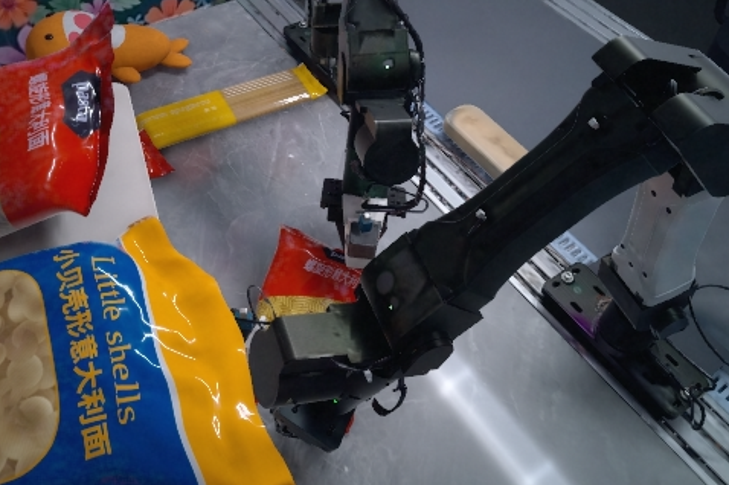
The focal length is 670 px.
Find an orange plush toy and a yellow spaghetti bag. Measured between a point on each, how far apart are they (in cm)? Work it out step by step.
Orange plush toy: pixel (136, 54), depth ~ 102.1 cm
Yellow spaghetti bag: pixel (234, 105), depth ~ 100.5 cm
Gap across the image ~ 17.3 cm
Depth gap = 102.1 - 100.5 = 1.6 cm
Total distance = sqrt(gap across the image**2 + depth gap**2) = sqrt(17.3**2 + 1.6**2) = 17.4 cm
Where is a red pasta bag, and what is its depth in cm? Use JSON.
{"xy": [52, 154], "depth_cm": 39.5}
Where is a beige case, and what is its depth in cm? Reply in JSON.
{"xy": [496, 145], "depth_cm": 95.8}
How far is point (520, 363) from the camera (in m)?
0.776
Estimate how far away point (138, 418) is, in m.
0.312
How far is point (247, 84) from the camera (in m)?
1.039
